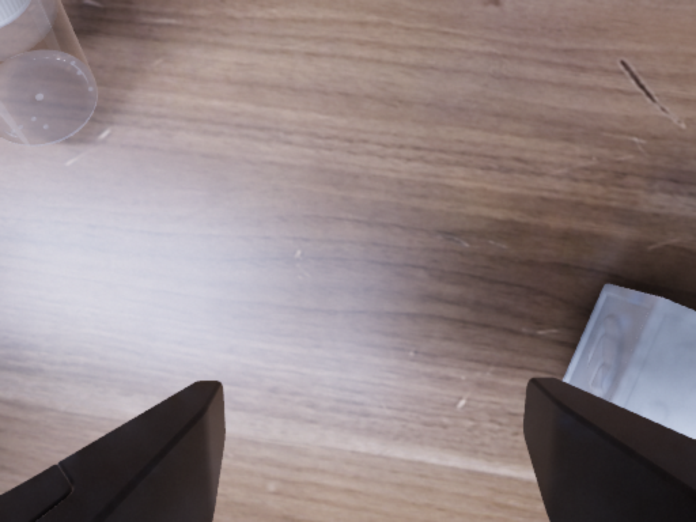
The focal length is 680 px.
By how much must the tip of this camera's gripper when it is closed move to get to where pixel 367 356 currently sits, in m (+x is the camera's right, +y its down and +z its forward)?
(0.004, 0.016, 0.176)

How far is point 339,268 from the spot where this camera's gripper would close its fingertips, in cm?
17.5

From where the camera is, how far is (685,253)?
0.926 ft

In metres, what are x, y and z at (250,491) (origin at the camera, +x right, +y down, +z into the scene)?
(-0.041, 0.098, 0.290)

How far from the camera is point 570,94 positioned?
0.28 metres

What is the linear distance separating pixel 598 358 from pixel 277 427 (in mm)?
133

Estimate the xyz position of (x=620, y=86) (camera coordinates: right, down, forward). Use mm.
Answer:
(111, -71, 278)

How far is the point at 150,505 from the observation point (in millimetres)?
73

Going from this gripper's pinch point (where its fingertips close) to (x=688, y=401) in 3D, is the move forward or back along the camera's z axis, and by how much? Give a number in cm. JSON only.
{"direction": "forward", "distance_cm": 12.3}

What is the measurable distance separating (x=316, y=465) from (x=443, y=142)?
0.15m

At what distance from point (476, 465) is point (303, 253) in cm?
11.6

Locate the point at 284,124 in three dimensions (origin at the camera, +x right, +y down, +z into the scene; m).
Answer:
(-0.026, -0.056, 0.280)

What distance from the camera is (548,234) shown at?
0.926 feet

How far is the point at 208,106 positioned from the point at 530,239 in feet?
0.47

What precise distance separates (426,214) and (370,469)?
0.363 ft

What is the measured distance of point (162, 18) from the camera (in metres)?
0.28

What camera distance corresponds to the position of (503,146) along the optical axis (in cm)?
28.0

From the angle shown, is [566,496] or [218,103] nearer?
[566,496]

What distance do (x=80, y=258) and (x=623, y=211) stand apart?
226mm

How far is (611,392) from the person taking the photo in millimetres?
242

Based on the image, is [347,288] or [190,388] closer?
[190,388]

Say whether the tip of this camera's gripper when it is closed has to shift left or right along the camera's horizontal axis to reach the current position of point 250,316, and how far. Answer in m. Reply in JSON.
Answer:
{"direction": "left", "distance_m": 0.045}

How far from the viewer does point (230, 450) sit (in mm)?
289

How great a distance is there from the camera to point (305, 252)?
284 millimetres

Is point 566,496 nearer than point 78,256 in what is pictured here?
Yes
